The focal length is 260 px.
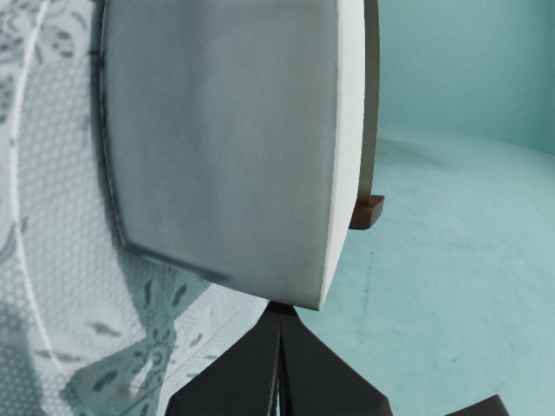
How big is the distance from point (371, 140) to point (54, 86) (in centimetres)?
25.3

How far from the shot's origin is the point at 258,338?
65 mm

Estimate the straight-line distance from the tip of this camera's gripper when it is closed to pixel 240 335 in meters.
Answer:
0.184

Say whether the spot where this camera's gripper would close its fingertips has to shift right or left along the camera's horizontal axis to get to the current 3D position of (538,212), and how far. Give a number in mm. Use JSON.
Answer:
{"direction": "right", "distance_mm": 844}

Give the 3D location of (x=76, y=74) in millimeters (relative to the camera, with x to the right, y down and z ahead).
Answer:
(-80, -53, 71)

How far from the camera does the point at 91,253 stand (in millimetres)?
93

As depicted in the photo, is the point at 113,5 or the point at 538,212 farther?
the point at 538,212

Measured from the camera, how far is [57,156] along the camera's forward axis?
72 millimetres

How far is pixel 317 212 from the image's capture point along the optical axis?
0.218 feet

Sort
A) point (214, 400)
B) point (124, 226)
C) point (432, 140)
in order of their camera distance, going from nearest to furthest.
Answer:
point (214, 400), point (124, 226), point (432, 140)

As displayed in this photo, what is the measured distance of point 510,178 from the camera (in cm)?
76.2

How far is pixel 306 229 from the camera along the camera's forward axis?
69 millimetres

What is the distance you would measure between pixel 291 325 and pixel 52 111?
0.115 m

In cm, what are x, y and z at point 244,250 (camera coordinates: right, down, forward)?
(-1.0, 1.3, 8.0)

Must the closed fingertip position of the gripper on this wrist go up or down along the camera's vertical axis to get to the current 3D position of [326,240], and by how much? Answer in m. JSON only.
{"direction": "up", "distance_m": 0.034}

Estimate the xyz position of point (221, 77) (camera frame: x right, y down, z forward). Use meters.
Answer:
(-0.015, -0.036, 0.063)

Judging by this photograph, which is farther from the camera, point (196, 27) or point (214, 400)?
point (196, 27)

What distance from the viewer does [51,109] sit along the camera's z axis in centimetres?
6.5

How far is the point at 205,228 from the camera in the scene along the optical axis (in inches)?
3.28

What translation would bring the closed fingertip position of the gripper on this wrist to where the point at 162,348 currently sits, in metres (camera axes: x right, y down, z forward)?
(-0.078, 0.051, 0.030)

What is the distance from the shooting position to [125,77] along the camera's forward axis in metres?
0.076

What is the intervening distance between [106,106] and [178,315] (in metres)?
0.137

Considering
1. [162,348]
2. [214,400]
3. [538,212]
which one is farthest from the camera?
[538,212]

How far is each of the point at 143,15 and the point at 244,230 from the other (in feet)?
0.280

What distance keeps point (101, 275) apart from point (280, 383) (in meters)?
0.093

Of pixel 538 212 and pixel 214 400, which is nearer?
pixel 214 400

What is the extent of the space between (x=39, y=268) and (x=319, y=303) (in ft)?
0.350
